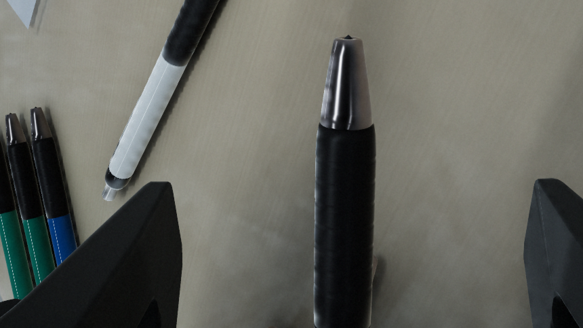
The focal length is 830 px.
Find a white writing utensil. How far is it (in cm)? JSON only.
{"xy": [190, 32], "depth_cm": 29.5}
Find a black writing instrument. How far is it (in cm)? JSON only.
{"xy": [351, 299], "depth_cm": 14.9}
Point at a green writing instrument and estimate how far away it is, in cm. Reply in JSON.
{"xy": [35, 222], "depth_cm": 42.0}
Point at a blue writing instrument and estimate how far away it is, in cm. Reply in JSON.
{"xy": [53, 179], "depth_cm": 39.8}
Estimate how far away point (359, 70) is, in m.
0.142
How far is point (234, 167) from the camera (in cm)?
30.5
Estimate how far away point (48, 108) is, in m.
0.404
